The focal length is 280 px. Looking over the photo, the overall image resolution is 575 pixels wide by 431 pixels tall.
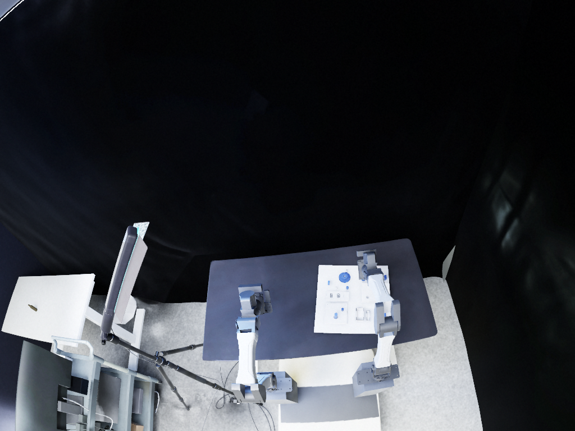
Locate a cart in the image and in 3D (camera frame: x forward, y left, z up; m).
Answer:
[92,362], at (1.304, 1.215, -0.918)

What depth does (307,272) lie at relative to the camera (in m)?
1.53

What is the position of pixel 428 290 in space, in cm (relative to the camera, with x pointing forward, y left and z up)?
(218.4, -122.0, -65.3)

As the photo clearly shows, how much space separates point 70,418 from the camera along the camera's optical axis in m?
1.03

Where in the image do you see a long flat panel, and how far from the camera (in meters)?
(118, 304), 0.805 meters

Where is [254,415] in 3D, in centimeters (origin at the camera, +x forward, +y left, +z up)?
(174.0, 24.9, -148.7)

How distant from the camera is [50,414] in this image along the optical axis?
0.87 metres

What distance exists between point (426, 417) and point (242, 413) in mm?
1371

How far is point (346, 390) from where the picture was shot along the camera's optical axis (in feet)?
5.09

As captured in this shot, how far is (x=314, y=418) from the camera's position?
1.46 meters

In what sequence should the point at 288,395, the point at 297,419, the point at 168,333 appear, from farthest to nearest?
the point at 168,333
the point at 297,419
the point at 288,395

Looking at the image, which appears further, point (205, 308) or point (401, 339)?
point (205, 308)

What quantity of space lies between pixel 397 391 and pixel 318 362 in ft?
2.26

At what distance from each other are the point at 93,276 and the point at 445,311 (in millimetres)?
2862

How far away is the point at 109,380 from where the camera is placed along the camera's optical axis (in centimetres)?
144.7

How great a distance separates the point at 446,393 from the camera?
1.61m

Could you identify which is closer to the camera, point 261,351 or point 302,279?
point 261,351

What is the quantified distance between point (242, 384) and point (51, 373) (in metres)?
1.23

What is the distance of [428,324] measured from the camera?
1.23 metres
